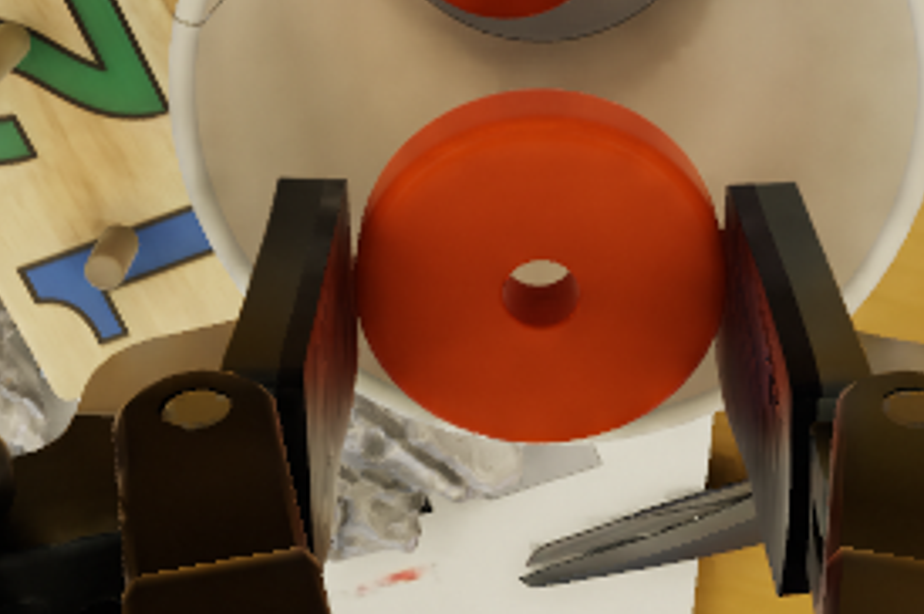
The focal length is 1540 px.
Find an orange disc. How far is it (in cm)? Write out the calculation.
Pixel: (639, 345)
Edge pixels: (354, 266), (727, 266)
Apparent size = 727 - 354 = 373 px
Actual size: about 3.7 cm
Depth = focal length * actual size / apparent size = 1540 * 3.7 / 373 = 15.3 cm
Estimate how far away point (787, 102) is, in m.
0.216
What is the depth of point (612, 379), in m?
0.156
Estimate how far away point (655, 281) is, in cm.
15.1
